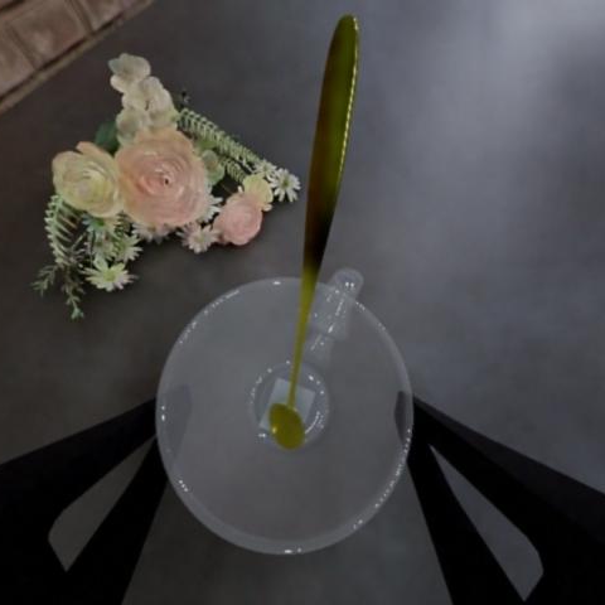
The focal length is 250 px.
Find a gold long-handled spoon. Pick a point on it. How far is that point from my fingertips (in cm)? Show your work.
Where the fingertips would meet: at (291, 400), depth: about 10.9 cm
Gold long-handled spoon: at (337, 100), depth: about 6.0 cm
Forward = object depth - fingertip depth = 6.0 - 10.9 = -4.9 cm
Right of the fingertips: about 1.0 cm
Down from the fingertips: about -9.1 cm
Distance = sqrt(forward^2 + right^2 + down^2) = sqrt((-4.9)^2 + 1.0^2 + (-9.1)^2) = 10.4 cm
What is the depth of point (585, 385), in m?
0.17
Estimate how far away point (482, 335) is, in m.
0.18
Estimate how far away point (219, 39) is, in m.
0.41
